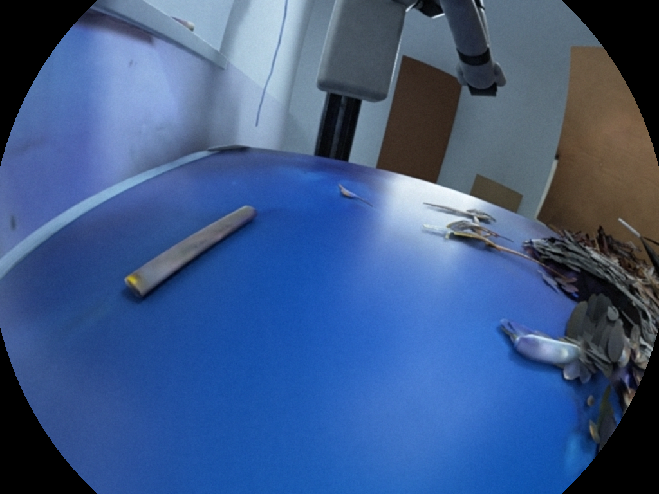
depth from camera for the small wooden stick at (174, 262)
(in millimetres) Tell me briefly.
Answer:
Somewhere near 60 mm.
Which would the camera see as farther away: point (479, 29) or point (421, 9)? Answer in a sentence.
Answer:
I think point (421, 9).
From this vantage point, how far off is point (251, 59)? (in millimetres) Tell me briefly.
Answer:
About 590 mm from the camera.
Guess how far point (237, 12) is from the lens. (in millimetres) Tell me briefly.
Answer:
About 339 mm from the camera.
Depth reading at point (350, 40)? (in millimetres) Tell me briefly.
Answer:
367 mm or so.
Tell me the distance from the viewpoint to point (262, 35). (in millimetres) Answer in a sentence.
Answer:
I'd say 597 mm.
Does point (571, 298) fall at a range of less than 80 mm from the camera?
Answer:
nope
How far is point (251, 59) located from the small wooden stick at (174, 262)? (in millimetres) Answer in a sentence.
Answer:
It's about 866 mm.
